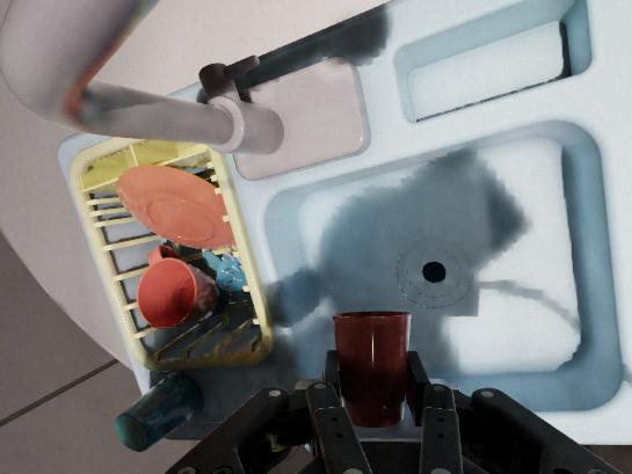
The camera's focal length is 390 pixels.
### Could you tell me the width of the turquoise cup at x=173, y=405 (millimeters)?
about 36 millimetres

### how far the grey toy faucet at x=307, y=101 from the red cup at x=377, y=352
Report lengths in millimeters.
about 142 millimetres

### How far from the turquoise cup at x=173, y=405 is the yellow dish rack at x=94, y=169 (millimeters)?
about 194 millimetres

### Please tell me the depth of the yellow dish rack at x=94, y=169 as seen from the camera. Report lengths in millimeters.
about 306 millimetres

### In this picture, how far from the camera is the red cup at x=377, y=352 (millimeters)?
about 182 millimetres

